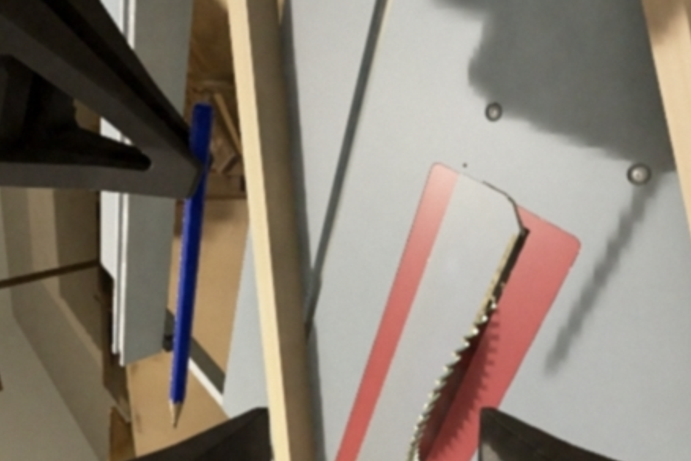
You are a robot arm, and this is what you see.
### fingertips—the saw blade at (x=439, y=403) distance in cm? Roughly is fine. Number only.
23

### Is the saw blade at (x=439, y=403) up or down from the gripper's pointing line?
down

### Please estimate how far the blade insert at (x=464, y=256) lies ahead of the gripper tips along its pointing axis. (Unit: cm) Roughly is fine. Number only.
20

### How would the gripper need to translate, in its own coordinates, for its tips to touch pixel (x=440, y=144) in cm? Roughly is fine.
right by 4, then up by 5, then forward by 21

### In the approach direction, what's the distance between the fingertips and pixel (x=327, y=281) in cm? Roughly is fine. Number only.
29

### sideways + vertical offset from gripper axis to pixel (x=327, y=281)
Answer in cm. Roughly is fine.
left by 4, then down by 6

